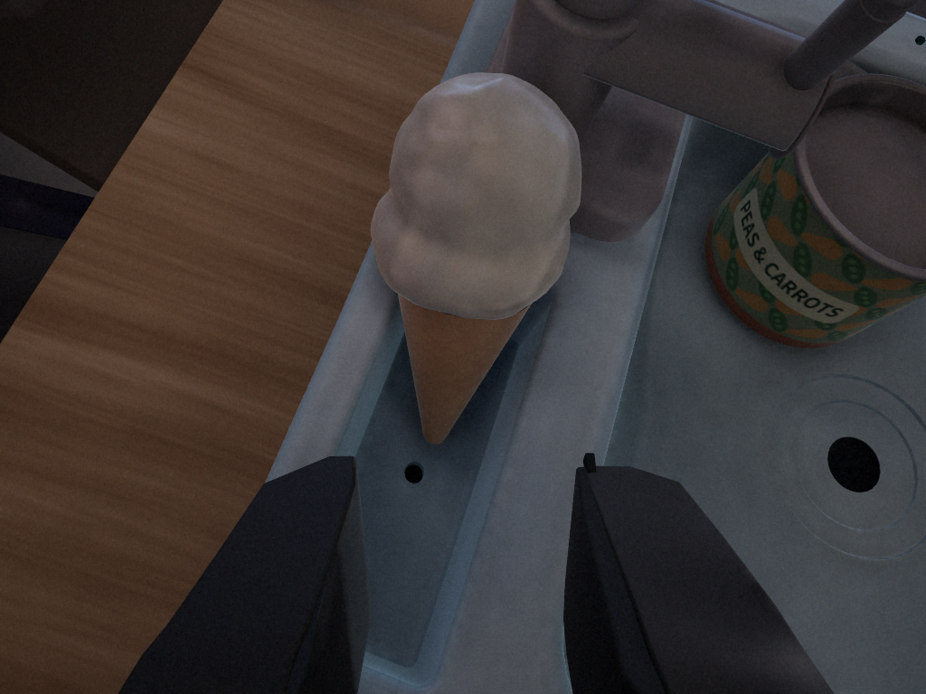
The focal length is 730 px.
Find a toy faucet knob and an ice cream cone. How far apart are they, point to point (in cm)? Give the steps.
Toy faucet knob: at (837, 33), depth ~ 12.3 cm
Ice cream cone: at (500, 167), depth ~ 12.7 cm
Difference in the image plane ~ 6.1 cm
Depth difference = 12.7 - 12.3 = 0.4 cm
Total distance = sqrt(difference in the image plane**2 + depth difference**2) = sqrt(6.1**2 + 0.4**2) = 6.1 cm
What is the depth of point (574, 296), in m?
0.175
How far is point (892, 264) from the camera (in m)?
0.187
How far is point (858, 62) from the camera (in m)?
0.220
